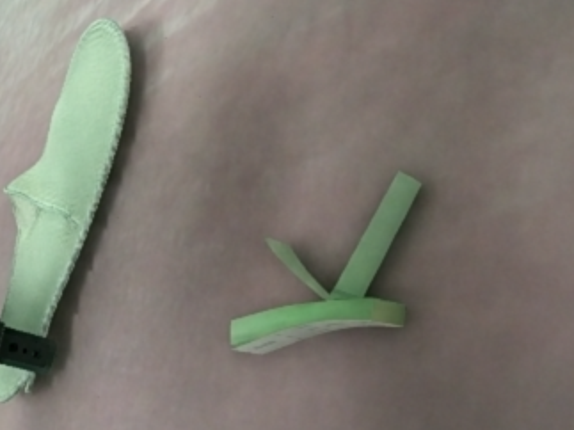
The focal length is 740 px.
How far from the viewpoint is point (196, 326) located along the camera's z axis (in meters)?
0.368

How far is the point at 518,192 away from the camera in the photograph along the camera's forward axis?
271 mm

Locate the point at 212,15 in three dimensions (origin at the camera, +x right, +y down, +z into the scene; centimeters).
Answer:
(-4.7, -12.2, 46.1)

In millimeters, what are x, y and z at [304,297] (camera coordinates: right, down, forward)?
(7, 36, 323)

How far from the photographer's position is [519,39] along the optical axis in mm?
294

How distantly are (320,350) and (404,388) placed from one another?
45mm

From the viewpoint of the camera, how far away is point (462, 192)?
0.286 meters

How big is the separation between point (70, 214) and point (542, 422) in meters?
0.324

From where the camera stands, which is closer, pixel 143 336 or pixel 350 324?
pixel 350 324

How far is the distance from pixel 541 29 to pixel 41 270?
0.334m

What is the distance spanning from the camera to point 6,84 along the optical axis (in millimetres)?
697

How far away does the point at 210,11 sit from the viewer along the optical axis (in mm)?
464

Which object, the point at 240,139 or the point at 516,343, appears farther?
the point at 240,139

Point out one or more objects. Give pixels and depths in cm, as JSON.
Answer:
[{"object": "white slipper", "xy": [48, 208], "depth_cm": 48.7}]

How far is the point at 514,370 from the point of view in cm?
24.7

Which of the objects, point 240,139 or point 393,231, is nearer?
point 393,231

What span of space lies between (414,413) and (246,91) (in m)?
0.209

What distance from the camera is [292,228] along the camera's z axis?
344 mm
